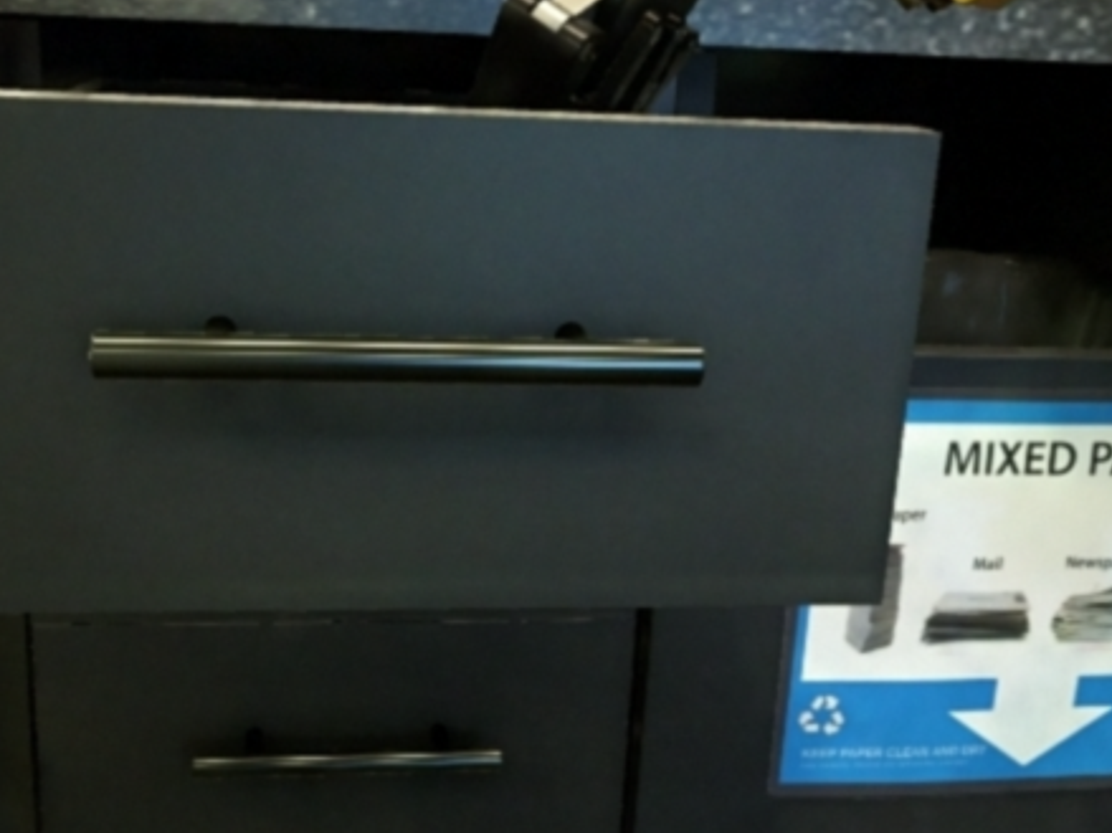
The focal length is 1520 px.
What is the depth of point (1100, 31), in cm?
71.7
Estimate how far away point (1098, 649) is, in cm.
83.0
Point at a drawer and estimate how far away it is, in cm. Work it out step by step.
Location: (474, 768)
Endpoints: (38, 750), (628, 731)
Size in pixels = √((628 − 38)² + (750 − 731)²) = 590 px
Physical size ≈ 30.4 cm
Distance from the camera = focal length × physical size ÷ size in pixels = 1520 × 30.4 ÷ 590 = 78.3 cm
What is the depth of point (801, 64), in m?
1.327
